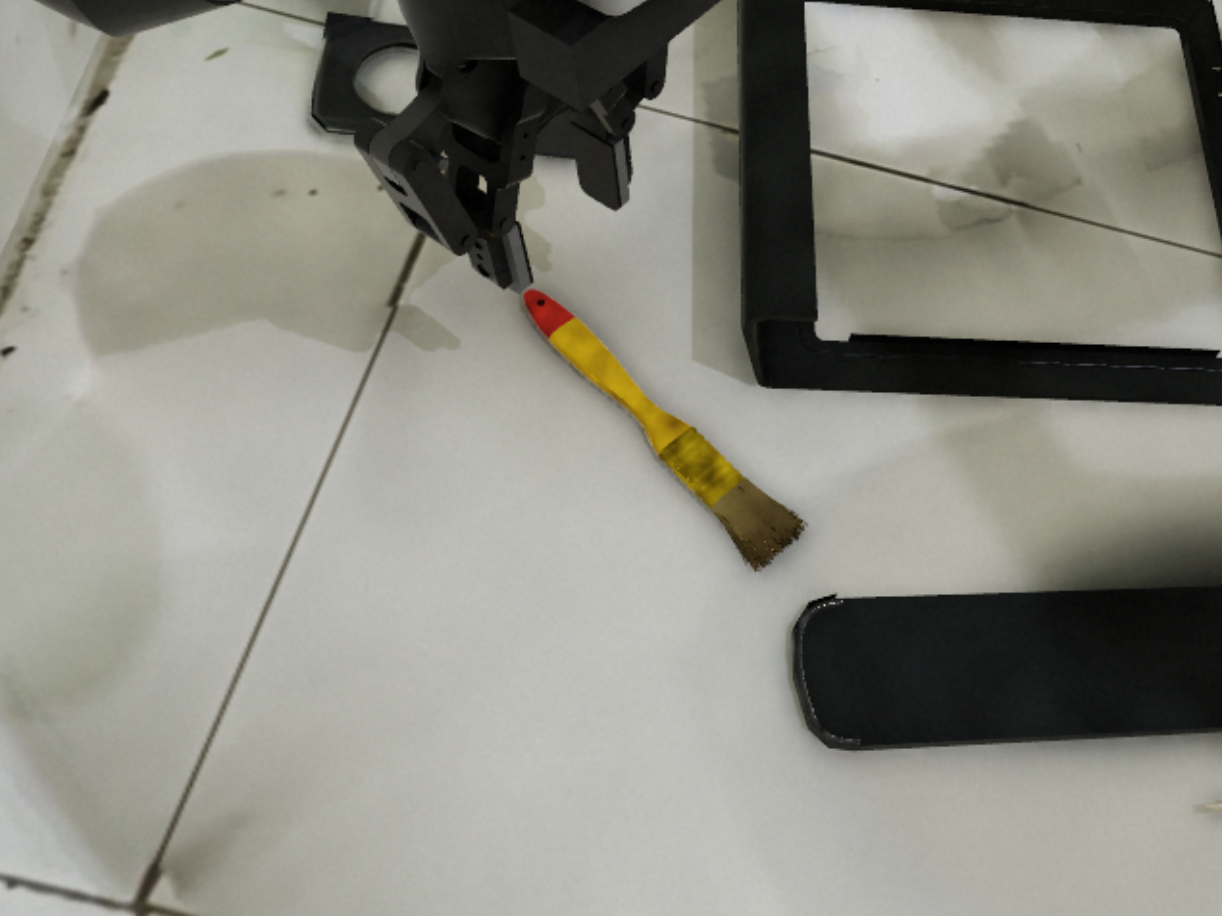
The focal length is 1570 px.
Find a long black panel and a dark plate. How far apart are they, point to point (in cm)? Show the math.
Long black panel: at (891, 645), depth ≈ 64.2 cm
Dark plate: at (355, 31), depth ≈ 76.2 cm
Difference across the image ≈ 37.5 cm
Depth difference = 76.2 - 64.2 = 12.0 cm
Total distance = √(difference across the image² + depth difference²) = √(37.5² + 12.0²) = 39.4 cm
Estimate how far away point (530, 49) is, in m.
0.45
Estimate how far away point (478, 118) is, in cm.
52.9
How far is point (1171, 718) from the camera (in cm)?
64.3
